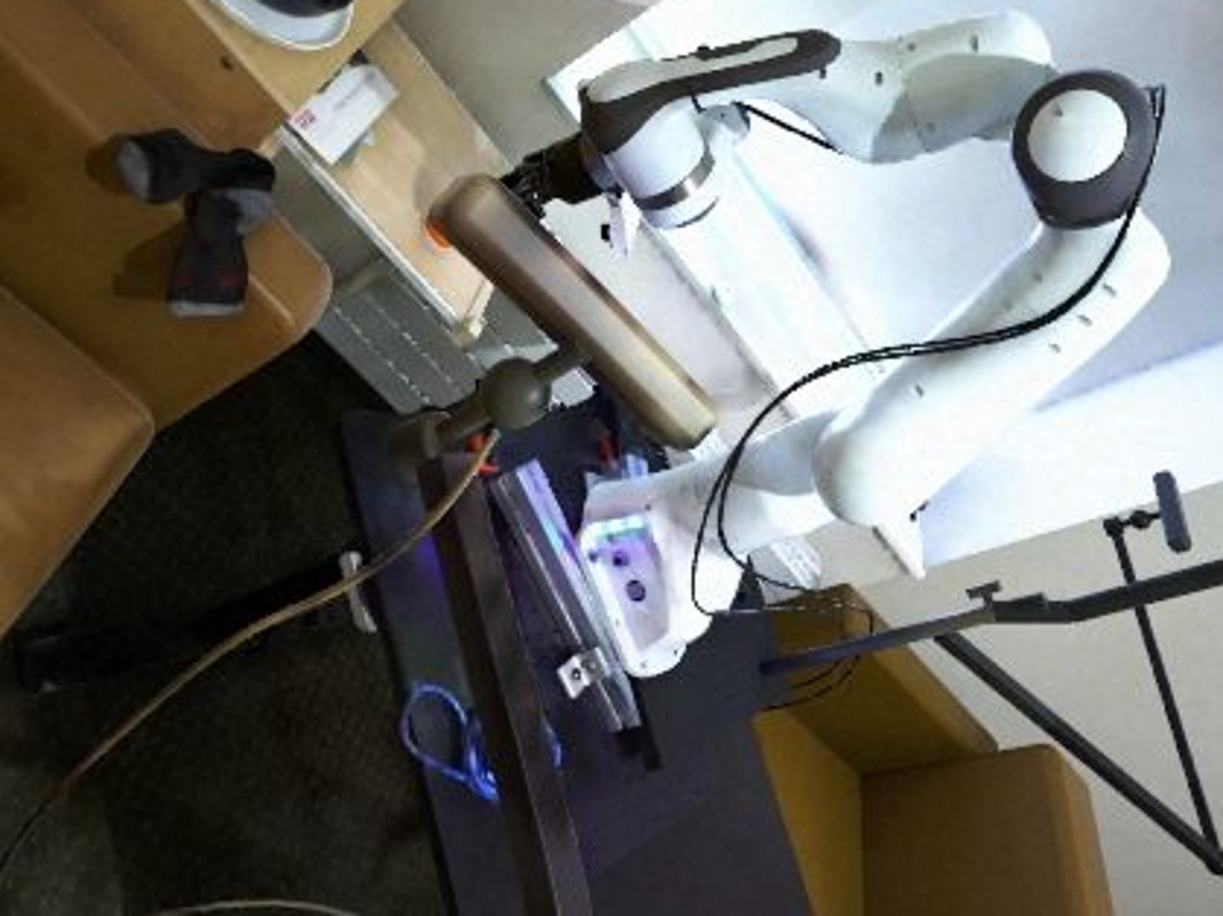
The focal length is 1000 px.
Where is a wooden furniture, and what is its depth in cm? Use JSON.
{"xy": [427, 164], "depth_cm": 131.6}
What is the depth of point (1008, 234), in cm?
192.0
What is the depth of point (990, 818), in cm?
198.9
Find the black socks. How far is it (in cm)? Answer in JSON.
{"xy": [159, 170], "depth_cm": 92.0}
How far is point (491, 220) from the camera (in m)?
0.428
